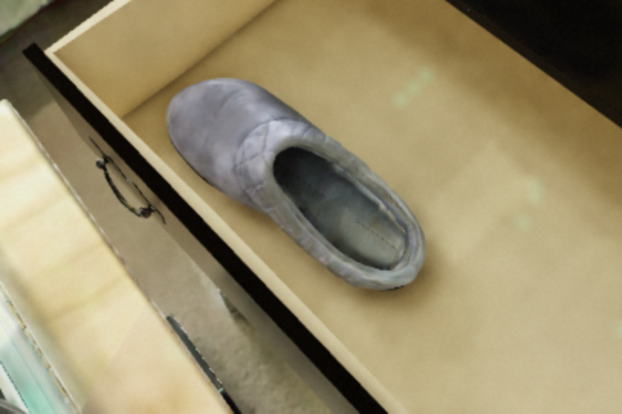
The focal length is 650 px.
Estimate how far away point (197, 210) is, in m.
0.44
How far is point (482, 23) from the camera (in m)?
0.48
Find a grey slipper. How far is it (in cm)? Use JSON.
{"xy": [240, 118], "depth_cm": 53.7}
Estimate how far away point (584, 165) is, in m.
0.58
